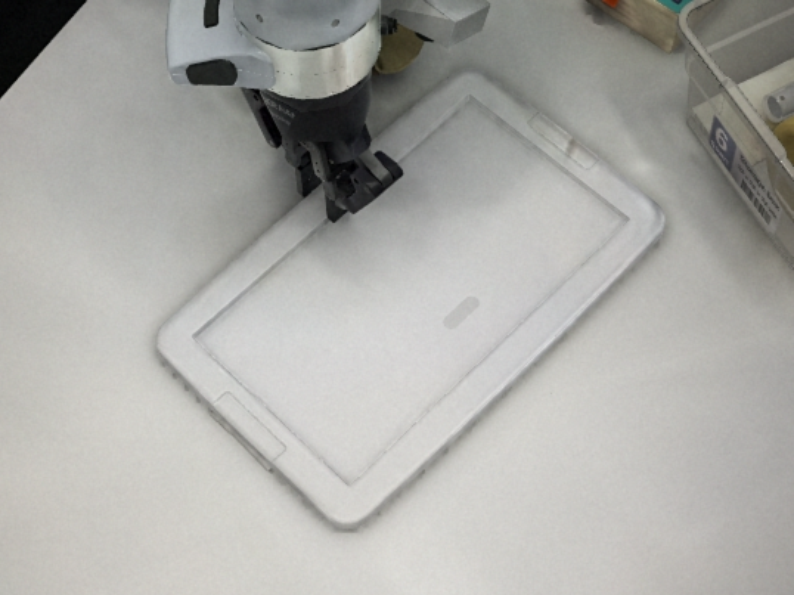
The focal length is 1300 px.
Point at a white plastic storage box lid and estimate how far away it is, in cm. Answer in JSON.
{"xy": [437, 253], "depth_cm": 94.3}
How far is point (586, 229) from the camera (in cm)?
94.4
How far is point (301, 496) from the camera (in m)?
0.879
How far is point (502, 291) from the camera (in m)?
0.927
